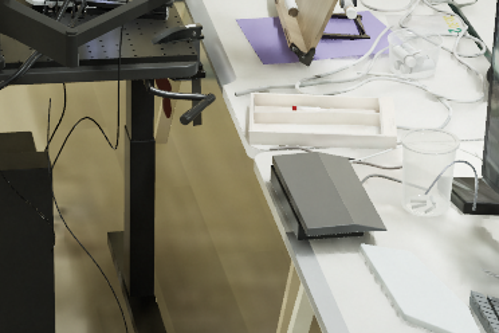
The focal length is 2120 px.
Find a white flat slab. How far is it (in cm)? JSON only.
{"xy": [405, 293], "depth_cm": 362.3}
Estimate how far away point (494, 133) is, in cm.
379.5
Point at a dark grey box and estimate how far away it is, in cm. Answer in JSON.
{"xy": [333, 204], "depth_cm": 381.9}
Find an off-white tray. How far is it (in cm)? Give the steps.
Position in the image: (352, 114)
Edges: (249, 118), (395, 123)
Size in the image = sqrt((395 - 249)^2 + (123 - 118)^2) = 146 px
Real size: about 29.3 cm
Depth = focal length * real size / size in the image = 2120 * 29.3 / 146 = 425.5 cm
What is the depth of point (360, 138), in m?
4.152
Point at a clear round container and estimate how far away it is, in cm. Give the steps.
Position in the image: (408, 65)
Edges: (389, 53), (439, 53)
Size in the image = 439 - 389 = 50 px
Real size: about 10.7 cm
Depth = focal length * real size / size in the image = 2120 * 10.7 / 50 = 453.7 cm
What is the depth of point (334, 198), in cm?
384.2
